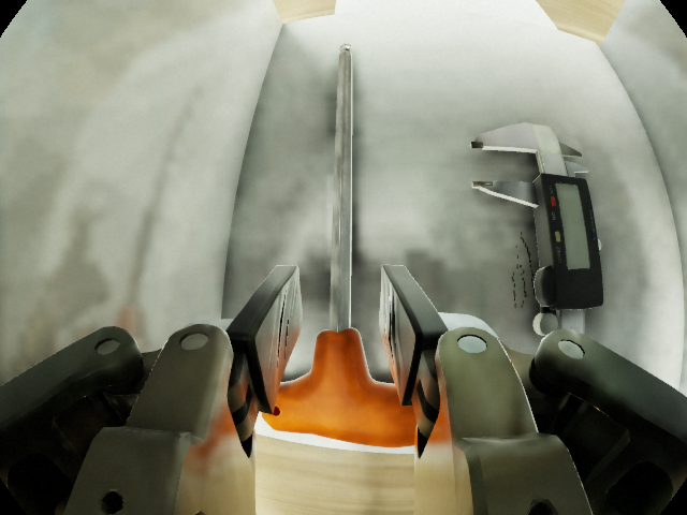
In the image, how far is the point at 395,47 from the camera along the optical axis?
0.150 m

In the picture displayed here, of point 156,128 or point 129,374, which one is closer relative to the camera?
point 129,374

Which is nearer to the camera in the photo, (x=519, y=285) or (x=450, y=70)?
(x=519, y=285)

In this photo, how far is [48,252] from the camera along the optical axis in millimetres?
45

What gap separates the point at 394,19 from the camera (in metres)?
0.157

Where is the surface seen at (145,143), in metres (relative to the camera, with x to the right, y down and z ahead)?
(-0.072, -0.041, 0.078)

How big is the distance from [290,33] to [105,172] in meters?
0.189

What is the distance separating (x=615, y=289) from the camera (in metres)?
0.097

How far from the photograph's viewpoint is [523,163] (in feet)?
0.394

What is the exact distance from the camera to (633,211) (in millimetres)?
101

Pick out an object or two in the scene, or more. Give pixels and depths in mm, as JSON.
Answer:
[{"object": "digital caliper", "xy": [576, 288], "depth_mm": 91}]

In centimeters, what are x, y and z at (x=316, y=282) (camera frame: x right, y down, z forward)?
(-1.2, 1.1, 12.7)

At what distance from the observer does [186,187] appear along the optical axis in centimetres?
10.5

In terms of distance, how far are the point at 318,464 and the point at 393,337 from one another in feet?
0.377

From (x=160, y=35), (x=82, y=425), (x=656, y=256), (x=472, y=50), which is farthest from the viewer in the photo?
(x=472, y=50)

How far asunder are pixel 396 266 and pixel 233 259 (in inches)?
3.63

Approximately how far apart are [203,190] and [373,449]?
14.2cm

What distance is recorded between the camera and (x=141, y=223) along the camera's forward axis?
0.081m
